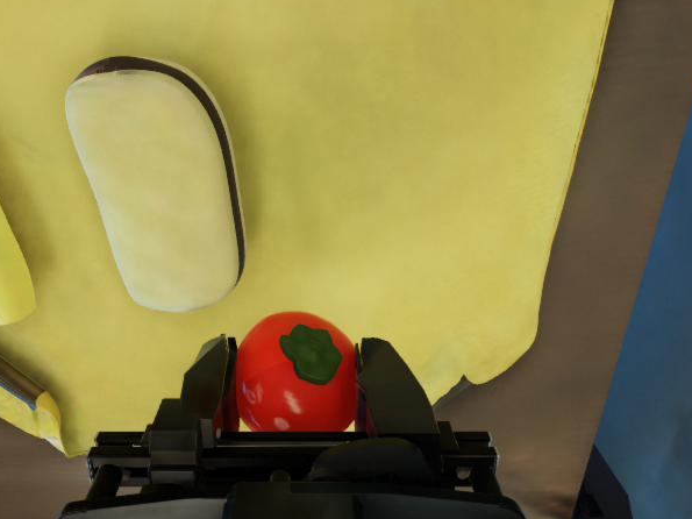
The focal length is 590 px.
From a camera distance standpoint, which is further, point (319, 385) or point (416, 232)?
point (416, 232)

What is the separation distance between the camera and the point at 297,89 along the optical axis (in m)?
0.219

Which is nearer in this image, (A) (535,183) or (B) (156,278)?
(B) (156,278)

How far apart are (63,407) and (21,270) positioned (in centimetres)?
8.7

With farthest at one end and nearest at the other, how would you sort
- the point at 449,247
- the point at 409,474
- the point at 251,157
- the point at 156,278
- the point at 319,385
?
the point at 449,247 > the point at 251,157 > the point at 156,278 > the point at 319,385 > the point at 409,474

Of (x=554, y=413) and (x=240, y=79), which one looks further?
(x=554, y=413)

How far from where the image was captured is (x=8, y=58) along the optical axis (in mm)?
208

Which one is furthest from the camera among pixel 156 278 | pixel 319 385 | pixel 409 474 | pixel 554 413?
pixel 554 413

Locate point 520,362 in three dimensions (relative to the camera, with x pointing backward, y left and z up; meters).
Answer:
(-0.281, -0.081, -0.048)

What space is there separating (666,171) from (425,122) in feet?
0.327

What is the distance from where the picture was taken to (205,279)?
0.692 ft

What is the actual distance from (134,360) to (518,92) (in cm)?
19.9

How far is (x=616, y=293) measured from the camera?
267 mm

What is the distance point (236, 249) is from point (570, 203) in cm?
13.6

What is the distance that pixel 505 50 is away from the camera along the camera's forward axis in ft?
0.714

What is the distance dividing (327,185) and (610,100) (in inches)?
4.35

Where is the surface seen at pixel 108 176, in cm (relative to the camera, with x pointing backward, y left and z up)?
(-19.0, 7.8, 2.7)

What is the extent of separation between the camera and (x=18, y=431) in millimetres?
284

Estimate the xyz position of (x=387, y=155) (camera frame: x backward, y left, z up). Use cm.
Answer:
(-23.2, -1.6, 4.0)

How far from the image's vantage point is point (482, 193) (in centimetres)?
24.1

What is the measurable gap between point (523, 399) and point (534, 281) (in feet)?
0.216

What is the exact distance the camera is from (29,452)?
29.0 cm

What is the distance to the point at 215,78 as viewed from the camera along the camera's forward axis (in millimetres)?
215
